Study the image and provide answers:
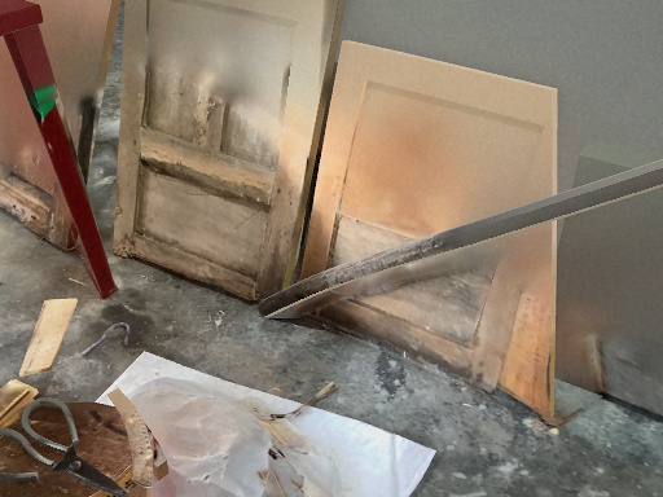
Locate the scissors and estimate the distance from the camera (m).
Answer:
(73, 469), 0.791 m

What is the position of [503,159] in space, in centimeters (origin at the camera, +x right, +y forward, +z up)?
(24.9, 107.9, 12.9)

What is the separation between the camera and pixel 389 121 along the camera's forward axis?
1156 millimetres

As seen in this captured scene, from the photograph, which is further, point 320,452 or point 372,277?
point 372,277

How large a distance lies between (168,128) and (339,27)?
38.2 cm

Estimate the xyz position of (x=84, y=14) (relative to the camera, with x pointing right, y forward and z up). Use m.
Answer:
(-0.457, 1.377, 0.433)

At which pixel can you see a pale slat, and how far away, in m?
[57, 325], 1.292 m

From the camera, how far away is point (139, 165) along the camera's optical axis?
1391 millimetres

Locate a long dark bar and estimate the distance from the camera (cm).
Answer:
[595,198], 96.0 cm

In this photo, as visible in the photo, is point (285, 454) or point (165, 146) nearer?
point (285, 454)

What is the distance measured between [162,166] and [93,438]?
2.109ft

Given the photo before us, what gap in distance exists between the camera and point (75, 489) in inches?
30.85

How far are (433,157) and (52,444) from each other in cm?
66.2

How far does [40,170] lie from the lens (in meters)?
1.53

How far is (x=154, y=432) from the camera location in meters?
0.95

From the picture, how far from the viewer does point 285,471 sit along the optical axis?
987 mm

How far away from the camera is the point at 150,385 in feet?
3.46

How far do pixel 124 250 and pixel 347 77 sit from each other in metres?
0.60

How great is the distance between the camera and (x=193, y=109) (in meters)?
1.31

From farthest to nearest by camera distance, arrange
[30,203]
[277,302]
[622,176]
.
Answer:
[30,203] > [277,302] > [622,176]
